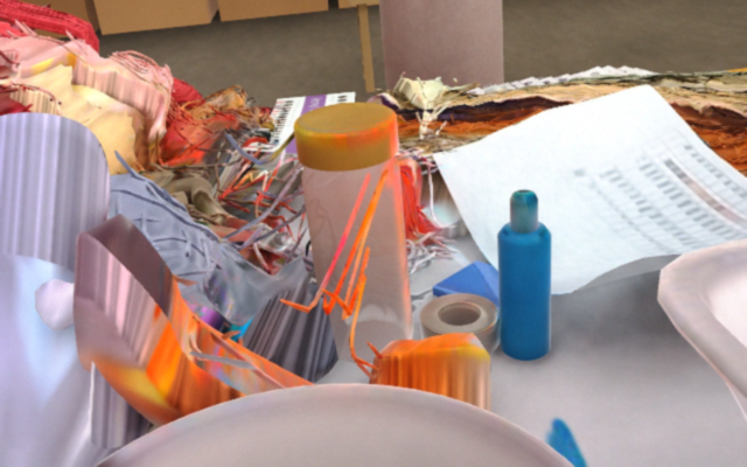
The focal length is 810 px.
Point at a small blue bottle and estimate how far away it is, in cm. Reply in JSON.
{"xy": [533, 267], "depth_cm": 44.6}
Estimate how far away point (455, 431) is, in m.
0.242
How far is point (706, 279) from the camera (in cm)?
26.6
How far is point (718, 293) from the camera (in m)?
0.268
